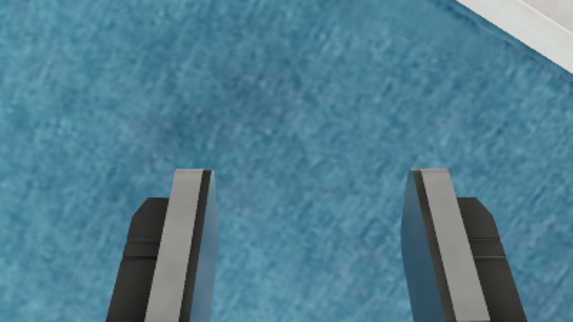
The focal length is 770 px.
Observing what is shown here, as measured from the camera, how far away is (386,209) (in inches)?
12.03

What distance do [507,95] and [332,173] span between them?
0.073m

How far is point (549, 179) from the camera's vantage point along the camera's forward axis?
0.290m

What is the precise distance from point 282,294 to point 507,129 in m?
0.115

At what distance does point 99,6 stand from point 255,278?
0.419 ft

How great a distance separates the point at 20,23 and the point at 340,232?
154 mm

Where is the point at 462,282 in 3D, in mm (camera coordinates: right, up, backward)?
(27, -19, -120)

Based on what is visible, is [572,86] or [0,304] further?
[0,304]

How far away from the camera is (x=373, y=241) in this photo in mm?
311

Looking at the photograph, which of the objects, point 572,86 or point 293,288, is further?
point 293,288

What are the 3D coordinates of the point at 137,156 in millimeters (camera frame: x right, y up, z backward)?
(-61, 2, -318)

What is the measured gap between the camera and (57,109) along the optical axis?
318 millimetres

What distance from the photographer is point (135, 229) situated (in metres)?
0.135

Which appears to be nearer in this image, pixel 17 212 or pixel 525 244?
pixel 525 244

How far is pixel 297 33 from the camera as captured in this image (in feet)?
0.949

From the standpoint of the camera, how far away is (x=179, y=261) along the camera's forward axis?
12.4 cm

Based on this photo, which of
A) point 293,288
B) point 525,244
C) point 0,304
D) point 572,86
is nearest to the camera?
point 572,86

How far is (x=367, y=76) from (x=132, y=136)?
3.93 inches

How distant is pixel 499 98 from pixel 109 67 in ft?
0.499

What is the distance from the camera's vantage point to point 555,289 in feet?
0.995

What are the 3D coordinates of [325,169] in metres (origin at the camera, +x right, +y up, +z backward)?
(0.015, -0.003, -0.305)

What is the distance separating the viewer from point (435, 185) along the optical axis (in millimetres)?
138

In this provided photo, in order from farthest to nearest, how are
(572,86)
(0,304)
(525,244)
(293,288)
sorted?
(0,304)
(293,288)
(525,244)
(572,86)
